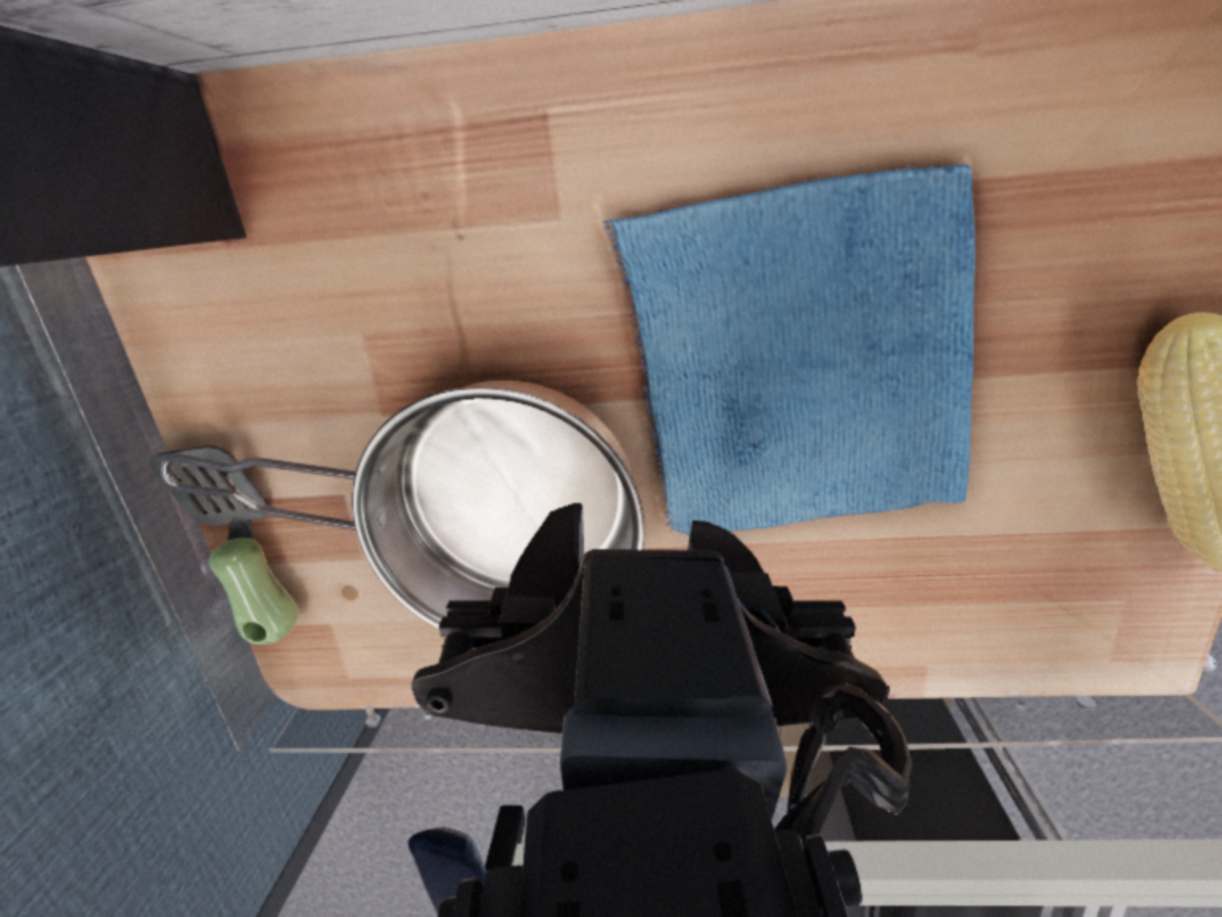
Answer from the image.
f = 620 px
Is the blue napkin more than 4.7 cm in width?
Options: Yes | No
Yes
Give me the depth of the silver metal pot.
Options: 22.5 cm | 33.3 cm
22.5 cm
